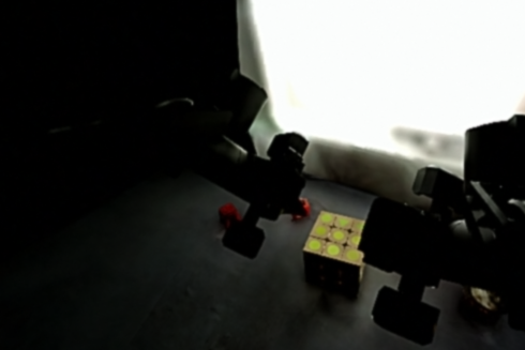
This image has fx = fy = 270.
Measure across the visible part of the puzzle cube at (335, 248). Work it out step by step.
True size ≈ 12.2 cm
Edge pixels: (326, 288), (343, 216)
Apparent size = sqrt((343 - 326)^2 + (288 - 216)^2) = 74 px
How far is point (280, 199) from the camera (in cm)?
31.0
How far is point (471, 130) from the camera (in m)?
0.230
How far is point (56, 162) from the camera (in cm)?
20.2
